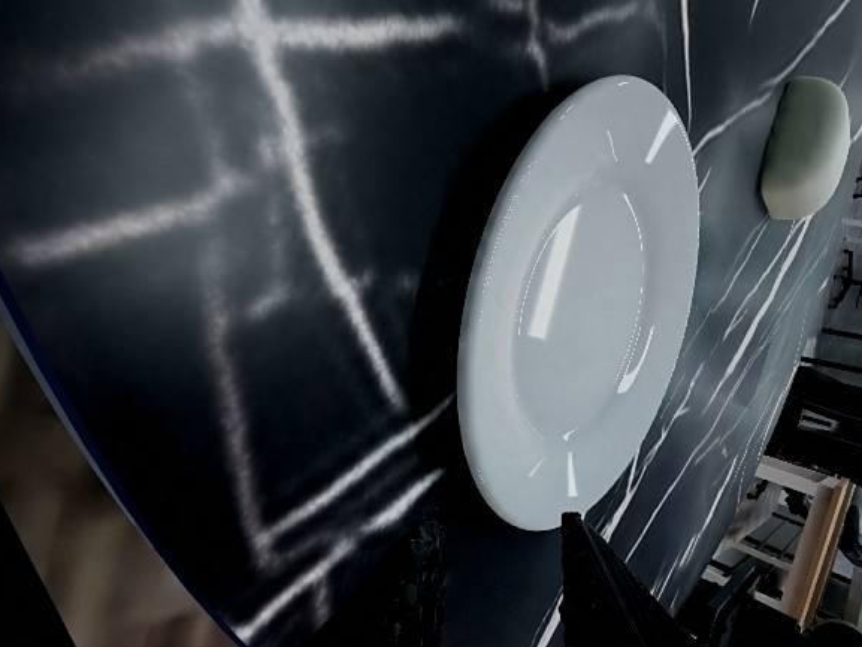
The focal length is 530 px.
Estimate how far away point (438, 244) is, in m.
0.13
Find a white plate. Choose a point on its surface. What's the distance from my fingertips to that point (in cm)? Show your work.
Where the fingertips would meet: pixel (500, 544), depth ~ 9.6 cm
White plate: pixel (590, 278), depth ~ 18.8 cm
Ahead = object depth - fingertip depth = 18.8 - 9.6 = 9.2 cm
Right of the fingertips ~ 3.3 cm
Down from the fingertips ~ -6.2 cm
Straight-line distance = sqrt(ahead**2 + right**2 + down**2) = sqrt(9.2**2 + 3.3**2 + (-6.2)**2) = 11.6 cm
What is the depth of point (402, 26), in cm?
10.9
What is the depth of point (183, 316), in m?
0.09
